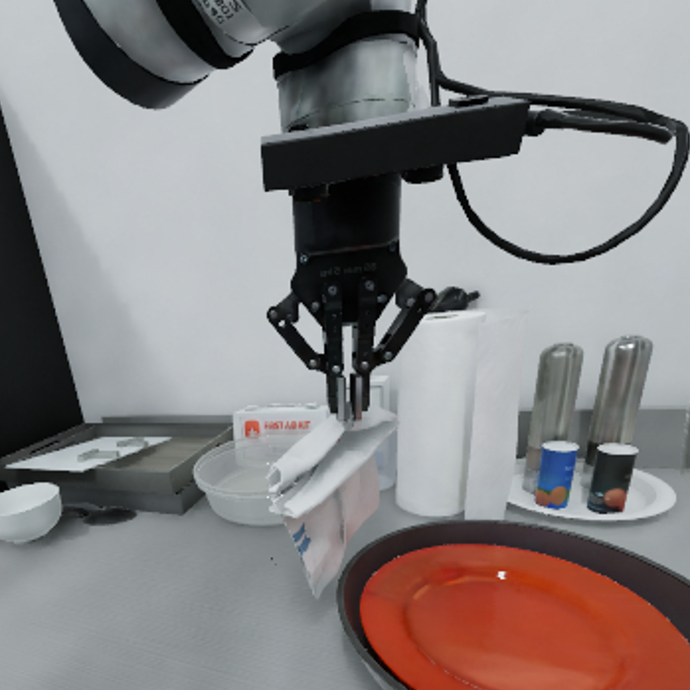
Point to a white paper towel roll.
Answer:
(449,406)

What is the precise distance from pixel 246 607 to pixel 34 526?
40.1 cm

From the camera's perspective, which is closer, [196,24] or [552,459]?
[196,24]

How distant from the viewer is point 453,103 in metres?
0.29

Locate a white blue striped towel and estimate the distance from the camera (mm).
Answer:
(319,483), 375 mm

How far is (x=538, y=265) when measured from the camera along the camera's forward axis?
85.8 cm

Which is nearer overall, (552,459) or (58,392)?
(552,459)

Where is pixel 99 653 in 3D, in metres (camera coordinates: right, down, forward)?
(-0.260, 0.327, 0.351)

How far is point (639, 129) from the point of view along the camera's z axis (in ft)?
0.85

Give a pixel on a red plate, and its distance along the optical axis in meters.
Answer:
(497, 635), 0.394 meters

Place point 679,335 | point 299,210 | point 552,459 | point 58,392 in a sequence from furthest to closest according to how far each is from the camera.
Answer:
point 58,392 → point 679,335 → point 552,459 → point 299,210

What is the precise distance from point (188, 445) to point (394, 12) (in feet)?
2.57

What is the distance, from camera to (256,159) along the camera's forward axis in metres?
0.92

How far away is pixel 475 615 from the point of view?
42.1 centimetres

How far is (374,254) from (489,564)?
14.18 inches

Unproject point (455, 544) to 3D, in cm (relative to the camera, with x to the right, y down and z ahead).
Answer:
(12.5, 24.7, 52.6)

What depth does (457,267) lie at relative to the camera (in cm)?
87.8

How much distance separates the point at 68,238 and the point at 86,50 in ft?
2.84

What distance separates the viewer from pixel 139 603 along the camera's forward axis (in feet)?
1.43

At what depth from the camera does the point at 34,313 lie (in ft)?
3.21
